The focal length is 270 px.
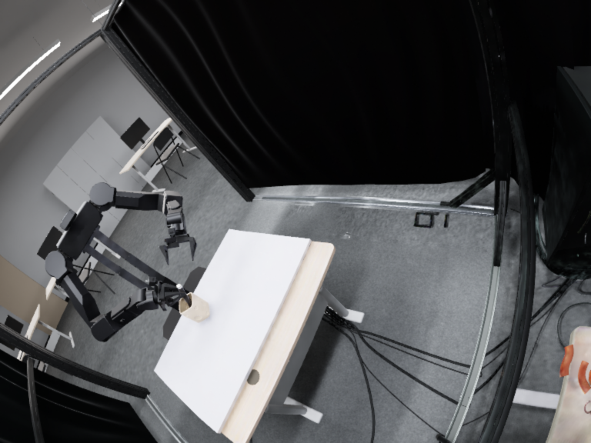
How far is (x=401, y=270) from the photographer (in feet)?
4.656

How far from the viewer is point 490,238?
122.2 centimetres

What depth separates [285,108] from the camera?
1.558 metres

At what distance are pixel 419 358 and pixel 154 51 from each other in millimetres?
2481

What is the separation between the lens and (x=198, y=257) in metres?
2.485

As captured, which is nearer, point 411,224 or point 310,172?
point 411,224

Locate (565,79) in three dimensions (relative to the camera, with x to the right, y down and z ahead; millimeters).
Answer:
(932, -491, 501)

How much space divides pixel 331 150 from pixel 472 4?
1.221 meters

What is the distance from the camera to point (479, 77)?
946 mm

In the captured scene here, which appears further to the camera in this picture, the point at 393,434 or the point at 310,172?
the point at 310,172

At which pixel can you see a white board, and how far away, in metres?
(239, 283), 1.075 metres

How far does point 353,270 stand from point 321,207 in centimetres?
63.9

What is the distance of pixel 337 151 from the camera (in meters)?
1.651

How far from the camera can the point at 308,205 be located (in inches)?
84.06

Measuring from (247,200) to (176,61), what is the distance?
145.4cm

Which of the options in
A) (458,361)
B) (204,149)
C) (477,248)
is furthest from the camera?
(204,149)

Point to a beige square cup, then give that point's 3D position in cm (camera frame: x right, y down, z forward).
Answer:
(198, 308), at (-38.6, 34.6, 98.7)

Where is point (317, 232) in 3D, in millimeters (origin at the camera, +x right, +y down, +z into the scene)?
(156, 79, 1916)

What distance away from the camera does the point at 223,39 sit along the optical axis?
1249mm
